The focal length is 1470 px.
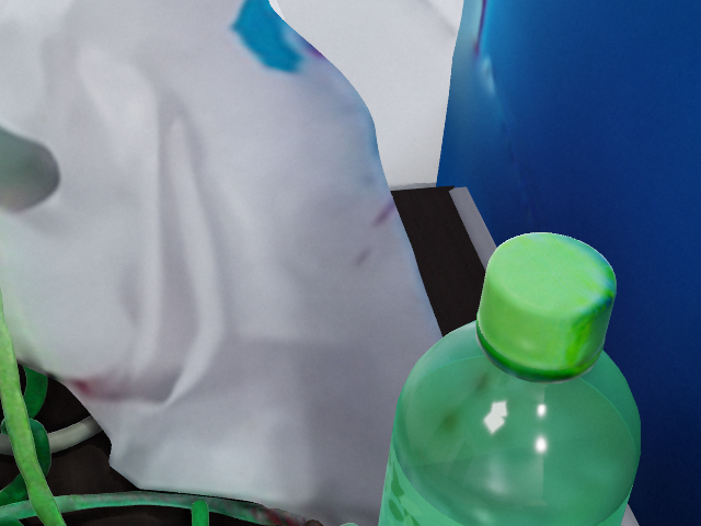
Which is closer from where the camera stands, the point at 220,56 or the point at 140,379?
the point at 220,56

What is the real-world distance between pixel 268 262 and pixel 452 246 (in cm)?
16.7

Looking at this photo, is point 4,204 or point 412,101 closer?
point 4,204

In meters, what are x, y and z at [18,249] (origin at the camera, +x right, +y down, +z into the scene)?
(-0.119, -0.005, 0.524)

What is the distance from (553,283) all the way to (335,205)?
0.606ft

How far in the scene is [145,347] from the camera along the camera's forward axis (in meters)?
0.54

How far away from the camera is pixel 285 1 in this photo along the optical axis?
0.62 meters

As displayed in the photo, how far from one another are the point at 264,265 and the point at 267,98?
5.8cm

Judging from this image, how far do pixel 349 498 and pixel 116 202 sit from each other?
5.39 inches

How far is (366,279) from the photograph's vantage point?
1.656 feet

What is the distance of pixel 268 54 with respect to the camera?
1.645 ft

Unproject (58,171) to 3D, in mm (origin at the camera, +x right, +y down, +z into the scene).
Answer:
(-107, -34, 540)

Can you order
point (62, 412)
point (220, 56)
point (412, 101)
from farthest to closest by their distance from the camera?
point (412, 101) → point (62, 412) → point (220, 56)

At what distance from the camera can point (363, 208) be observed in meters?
0.51

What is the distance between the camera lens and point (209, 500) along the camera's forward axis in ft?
1.74

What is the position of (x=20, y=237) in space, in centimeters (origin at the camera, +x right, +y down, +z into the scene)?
(-11.8, -0.9, 52.7)

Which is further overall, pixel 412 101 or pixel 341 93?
pixel 412 101

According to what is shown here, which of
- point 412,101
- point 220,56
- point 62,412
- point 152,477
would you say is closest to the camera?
point 220,56

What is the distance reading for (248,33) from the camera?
49.6 cm

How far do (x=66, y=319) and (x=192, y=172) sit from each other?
78 millimetres

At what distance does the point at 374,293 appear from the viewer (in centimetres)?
50.5

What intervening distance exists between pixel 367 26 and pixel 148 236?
0.17 meters

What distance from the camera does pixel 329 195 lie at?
505 millimetres
